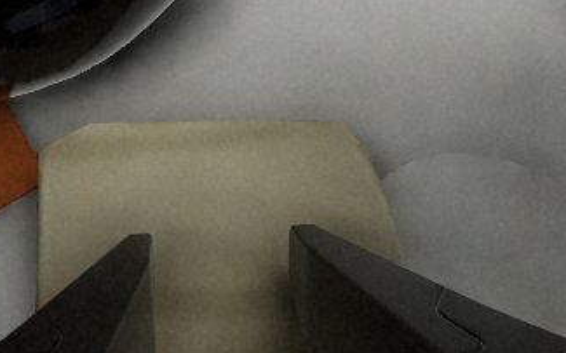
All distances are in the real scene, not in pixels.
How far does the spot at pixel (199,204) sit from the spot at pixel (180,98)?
1.0 inches
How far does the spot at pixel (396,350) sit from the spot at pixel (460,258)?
2.5 inches
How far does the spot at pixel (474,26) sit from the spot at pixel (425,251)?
2.1 inches
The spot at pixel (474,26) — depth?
5.7 inches
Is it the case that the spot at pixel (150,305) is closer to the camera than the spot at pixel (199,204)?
yes
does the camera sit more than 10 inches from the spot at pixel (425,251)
no
